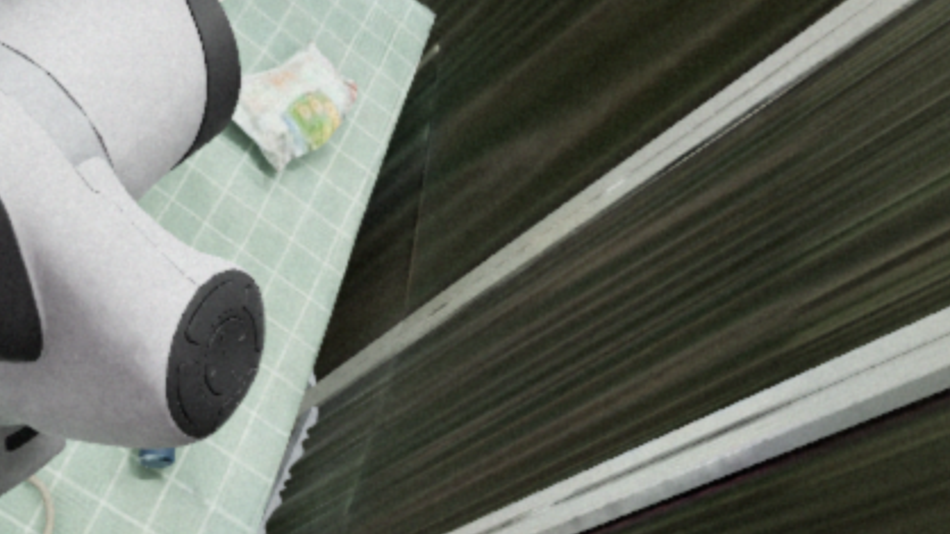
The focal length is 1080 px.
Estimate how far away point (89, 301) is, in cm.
39.4
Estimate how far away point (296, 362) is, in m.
0.979
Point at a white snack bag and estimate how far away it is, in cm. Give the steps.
Pixel: (310, 98)
Endpoints: (268, 70), (327, 139)
Span in pixels = sqrt((327 - 268)**2 + (139 - 70)**2) = 91 px
True span ~ 8.9 cm
Distance from the camera = focal length * true span / span in pixels = 1080 * 8.9 / 91 = 105.6 cm
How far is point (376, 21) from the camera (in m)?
1.264
